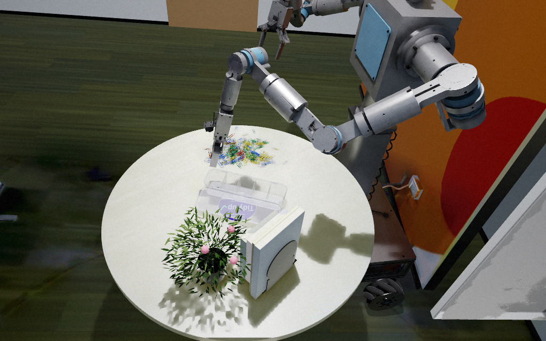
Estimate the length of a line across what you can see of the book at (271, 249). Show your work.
Real span ≈ 22.5 cm
Opposite edges: (251, 278), (302, 208)
Span in pixels = √((302 − 251)² + (278 − 208)²) = 87 px
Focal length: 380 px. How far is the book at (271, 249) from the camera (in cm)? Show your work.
Depth = focal length × real span ÷ span in pixels = 380 × 22.5 ÷ 87 = 98.3 cm
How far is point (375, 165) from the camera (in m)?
1.52
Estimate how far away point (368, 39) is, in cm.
121.6
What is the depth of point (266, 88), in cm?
101.5
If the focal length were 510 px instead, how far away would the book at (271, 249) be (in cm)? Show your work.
Depth = focal length × real span ÷ span in pixels = 510 × 22.5 ÷ 87 = 131.9 cm
